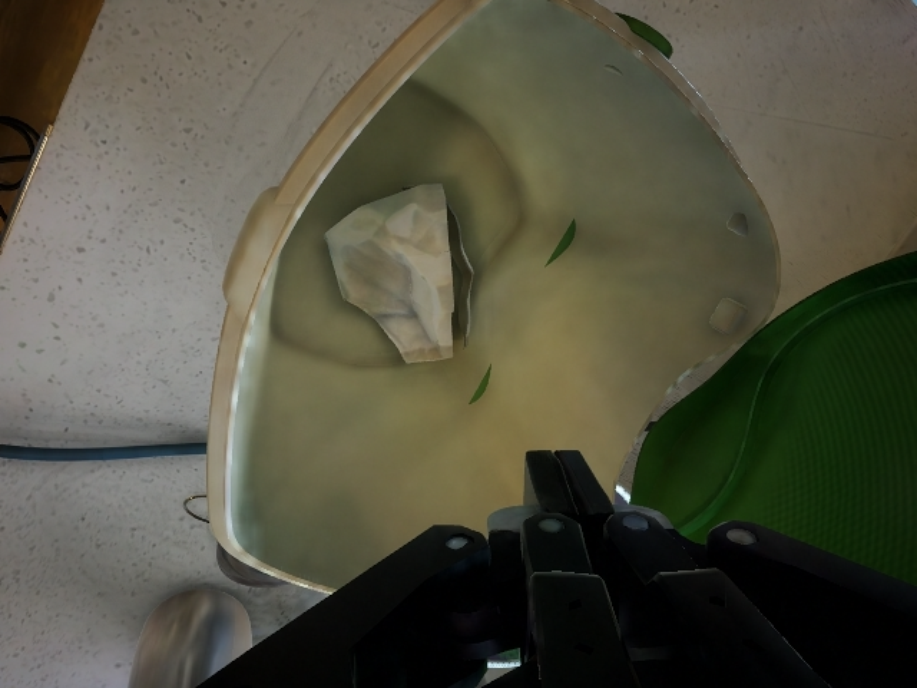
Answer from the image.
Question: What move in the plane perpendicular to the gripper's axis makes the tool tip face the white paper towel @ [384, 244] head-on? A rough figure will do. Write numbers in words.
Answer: Six centimetres left, four centimetres up.

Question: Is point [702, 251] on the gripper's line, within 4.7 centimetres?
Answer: No.

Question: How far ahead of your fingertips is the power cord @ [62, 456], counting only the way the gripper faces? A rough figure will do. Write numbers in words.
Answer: Twenty-four centimetres.

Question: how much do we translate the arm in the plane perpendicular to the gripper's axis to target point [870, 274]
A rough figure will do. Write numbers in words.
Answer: Fourteen centimetres right, four centimetres up.

